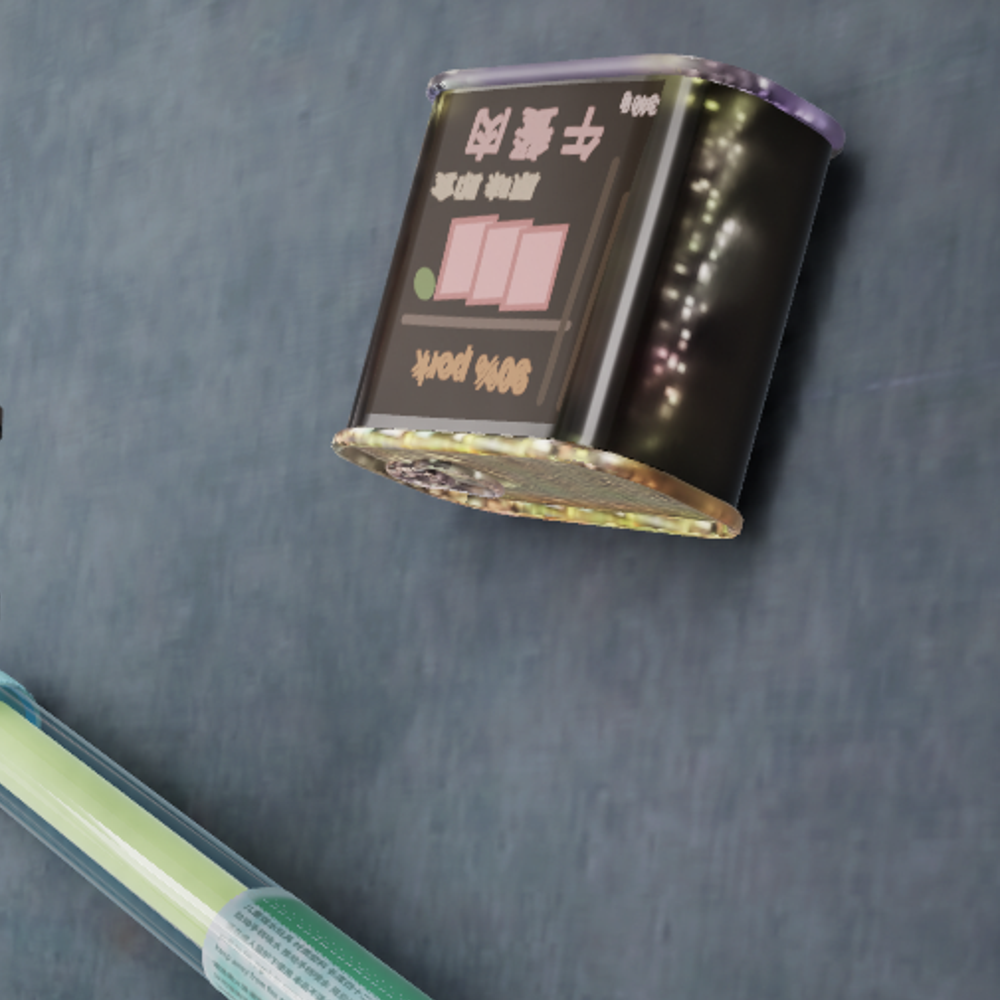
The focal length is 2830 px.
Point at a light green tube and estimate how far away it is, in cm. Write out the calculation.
Location: (300, 983)
Edges: (209, 980), (279, 886)
Apparent size = √((279 - 209)² + (980 - 886)²) = 117 px
Real size ≈ 2.7 cm
Distance = focal length · real size / apparent size = 2830 · 2.7 / 117 = 65.3 cm
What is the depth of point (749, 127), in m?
0.58
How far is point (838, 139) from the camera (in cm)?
59.6
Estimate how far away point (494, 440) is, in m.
0.59
